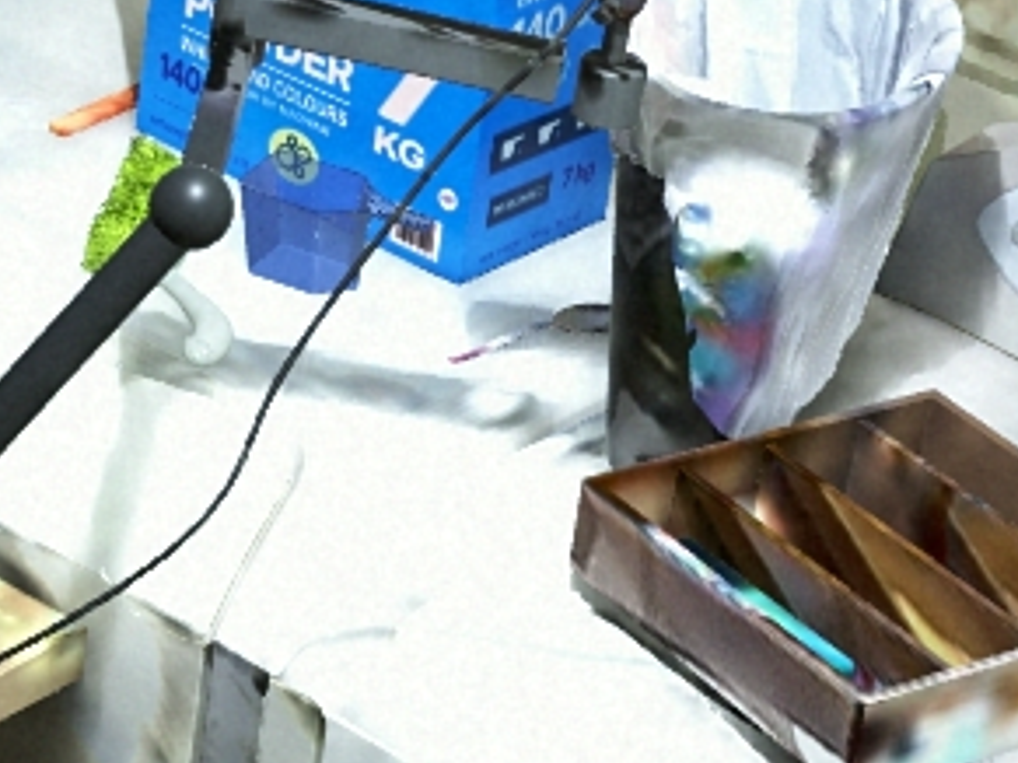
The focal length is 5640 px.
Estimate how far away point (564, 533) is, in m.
3.43
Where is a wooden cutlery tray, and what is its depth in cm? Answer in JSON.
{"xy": [1005, 645], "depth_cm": 326.3}
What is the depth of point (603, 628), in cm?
336.6
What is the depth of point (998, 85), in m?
4.10
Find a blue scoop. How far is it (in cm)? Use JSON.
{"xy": [320, 201], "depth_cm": 368.7}
